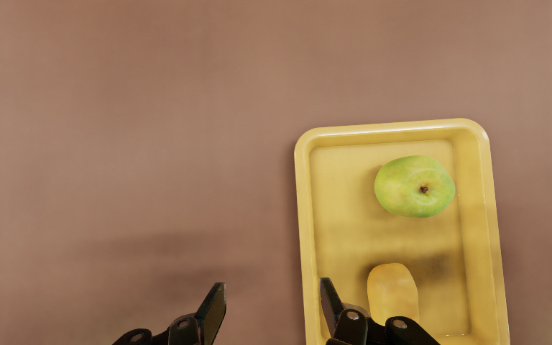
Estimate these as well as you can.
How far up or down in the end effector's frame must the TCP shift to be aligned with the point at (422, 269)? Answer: 52 mm down
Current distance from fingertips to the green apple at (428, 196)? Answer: About 208 mm
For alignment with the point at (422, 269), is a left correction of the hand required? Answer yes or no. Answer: No
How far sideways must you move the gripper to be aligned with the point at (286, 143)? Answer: 14 mm right
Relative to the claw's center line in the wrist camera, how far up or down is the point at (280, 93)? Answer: 217 mm up
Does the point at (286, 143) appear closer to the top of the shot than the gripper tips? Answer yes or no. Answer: Yes
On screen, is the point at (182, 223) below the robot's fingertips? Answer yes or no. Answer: No
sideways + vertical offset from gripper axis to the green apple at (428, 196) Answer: 178 mm right; 61 mm up
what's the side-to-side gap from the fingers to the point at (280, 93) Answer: 5 mm right
